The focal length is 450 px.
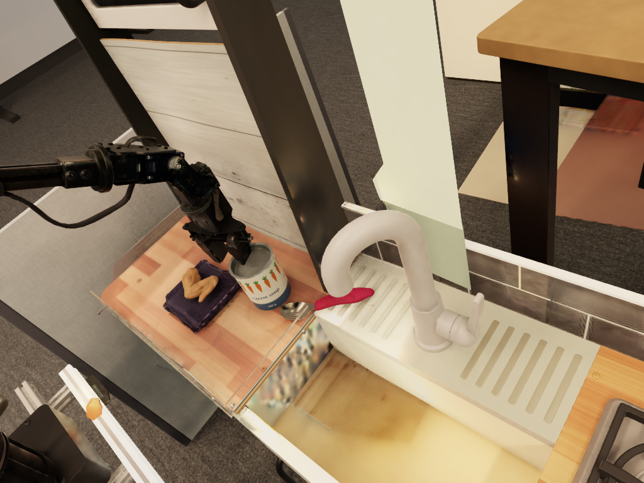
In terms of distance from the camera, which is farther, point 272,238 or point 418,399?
point 272,238

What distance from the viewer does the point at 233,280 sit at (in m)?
0.69

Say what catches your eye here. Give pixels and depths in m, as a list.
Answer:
- brown chicken wing [194, 288]: 0.684 m
- tap spout [338, 252]: 0.392 m
- tap lever [468, 335]: 0.474 m
- soup can [261, 291]: 0.620 m

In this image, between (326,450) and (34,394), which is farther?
(34,394)

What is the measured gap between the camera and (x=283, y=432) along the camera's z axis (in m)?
0.62

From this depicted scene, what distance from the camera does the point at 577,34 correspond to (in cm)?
54.0

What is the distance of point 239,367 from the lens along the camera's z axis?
60.1 centimetres

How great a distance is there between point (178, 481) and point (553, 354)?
3.111 ft

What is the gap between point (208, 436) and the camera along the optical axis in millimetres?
1133

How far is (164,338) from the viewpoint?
67.9 centimetres

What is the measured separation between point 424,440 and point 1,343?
5.497 feet

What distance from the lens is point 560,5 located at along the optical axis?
0.60m

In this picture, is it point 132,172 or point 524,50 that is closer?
point 132,172

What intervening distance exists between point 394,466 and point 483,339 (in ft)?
0.63

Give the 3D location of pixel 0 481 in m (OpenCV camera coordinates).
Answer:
(-0.312, 0.233, 0.440)

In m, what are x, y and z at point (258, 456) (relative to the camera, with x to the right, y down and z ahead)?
(-0.149, 0.503, 1.060)

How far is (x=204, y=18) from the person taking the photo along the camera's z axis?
455 mm

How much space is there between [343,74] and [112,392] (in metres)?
1.81
